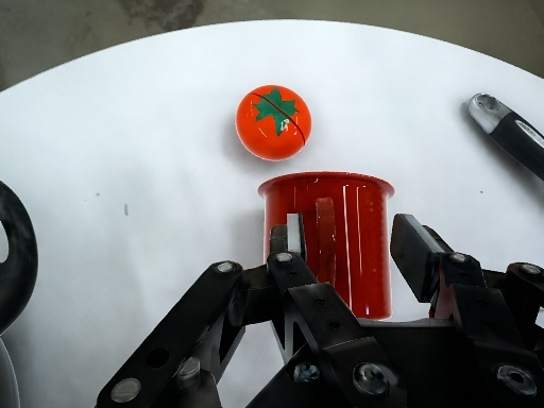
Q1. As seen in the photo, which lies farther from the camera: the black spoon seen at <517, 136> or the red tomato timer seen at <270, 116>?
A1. It's the black spoon.

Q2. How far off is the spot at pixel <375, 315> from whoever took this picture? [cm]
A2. That's 19.7cm.

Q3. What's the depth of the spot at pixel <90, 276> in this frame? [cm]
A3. 26.1cm or so.

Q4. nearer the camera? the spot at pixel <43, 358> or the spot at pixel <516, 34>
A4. The spot at pixel <43, 358> is closer.

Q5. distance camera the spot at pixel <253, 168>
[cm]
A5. It's roughly 29.7cm from the lens.

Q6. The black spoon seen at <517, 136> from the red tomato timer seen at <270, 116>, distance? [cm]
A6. It comes to 21.0cm.

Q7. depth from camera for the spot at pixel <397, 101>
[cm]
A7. Somewhere near 32.9cm.

